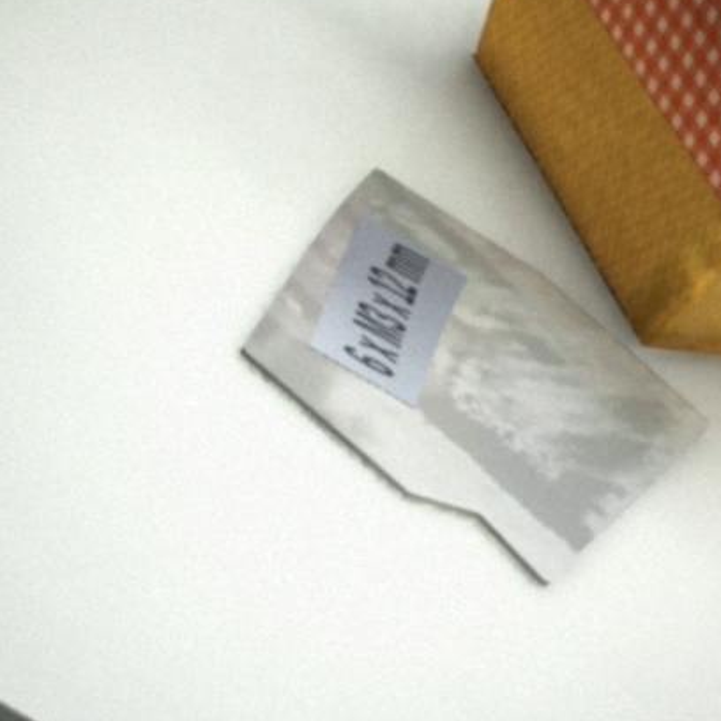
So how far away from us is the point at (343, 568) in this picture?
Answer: approx. 44 cm
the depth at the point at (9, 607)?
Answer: approx. 39 cm
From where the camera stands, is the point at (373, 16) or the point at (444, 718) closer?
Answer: the point at (444, 718)
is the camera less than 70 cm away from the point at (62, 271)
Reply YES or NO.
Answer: YES
